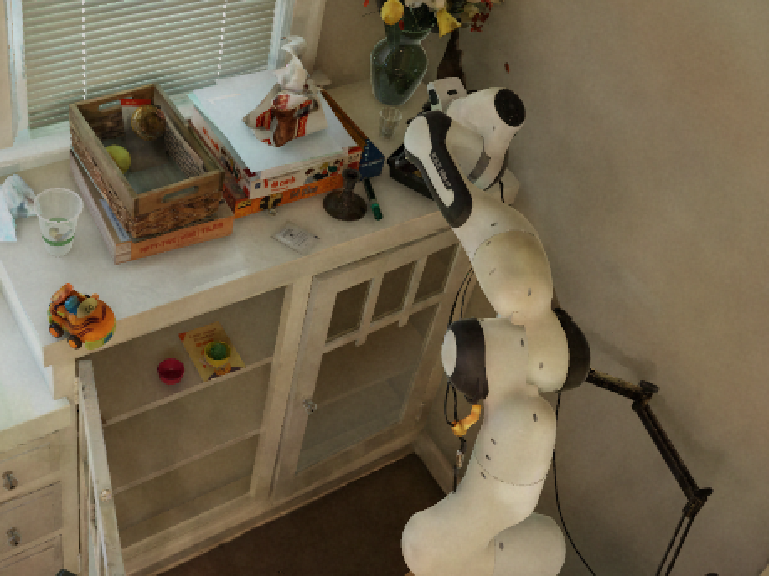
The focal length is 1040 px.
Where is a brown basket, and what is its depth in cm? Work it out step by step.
Pixel: (195, 181)
Endpoints: (99, 189), (192, 128)
Span in pixels = √((192 - 99)² + (189 - 128)²) = 111 px
Physical span ≈ 21.8 cm
Depth = focal length · physical span / span in pixels = 1040 · 21.8 / 111 = 204.3 cm
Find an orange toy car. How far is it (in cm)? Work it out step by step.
Pixel: (96, 330)
Endpoints: (51, 300), (112, 337)
Span in pixels = √((112 - 51)² + (337 - 300)²) = 71 px
Physical span ≈ 12.5 cm
Depth = focal length · physical span / span in pixels = 1040 · 12.5 / 71 = 183.1 cm
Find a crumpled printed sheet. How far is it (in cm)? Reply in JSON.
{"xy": [275, 119], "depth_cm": 217.9}
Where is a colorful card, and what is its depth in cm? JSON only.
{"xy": [198, 344], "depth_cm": 237.1}
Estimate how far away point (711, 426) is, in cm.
204.0
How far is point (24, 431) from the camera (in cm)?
197.8
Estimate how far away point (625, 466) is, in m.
2.29
